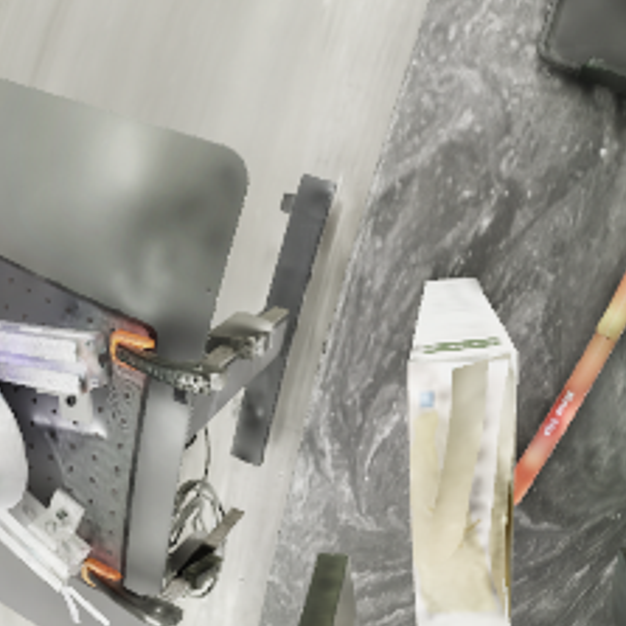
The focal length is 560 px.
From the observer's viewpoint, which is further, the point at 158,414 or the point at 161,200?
the point at 158,414

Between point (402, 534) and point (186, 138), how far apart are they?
339mm

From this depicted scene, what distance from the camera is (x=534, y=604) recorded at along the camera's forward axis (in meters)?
0.316

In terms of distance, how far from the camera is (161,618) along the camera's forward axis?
47.9cm

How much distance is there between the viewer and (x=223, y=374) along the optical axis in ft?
1.419

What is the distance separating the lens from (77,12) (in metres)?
1.234

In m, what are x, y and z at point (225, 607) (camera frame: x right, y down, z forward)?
(-0.275, 0.816, 1.422)

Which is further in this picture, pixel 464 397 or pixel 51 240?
pixel 51 240

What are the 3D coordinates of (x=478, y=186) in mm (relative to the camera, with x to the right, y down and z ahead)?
(86, -66, 279)

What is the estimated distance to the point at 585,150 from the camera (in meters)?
0.263

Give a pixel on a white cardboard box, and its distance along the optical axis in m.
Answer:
[473, 498], 0.137 m

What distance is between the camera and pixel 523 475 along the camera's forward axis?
0.288 metres

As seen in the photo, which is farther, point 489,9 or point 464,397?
point 489,9

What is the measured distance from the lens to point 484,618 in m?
0.146

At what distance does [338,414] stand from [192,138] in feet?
0.852

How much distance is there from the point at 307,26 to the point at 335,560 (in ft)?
3.916

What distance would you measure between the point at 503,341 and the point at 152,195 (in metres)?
0.381

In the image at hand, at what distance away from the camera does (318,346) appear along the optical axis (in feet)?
4.010
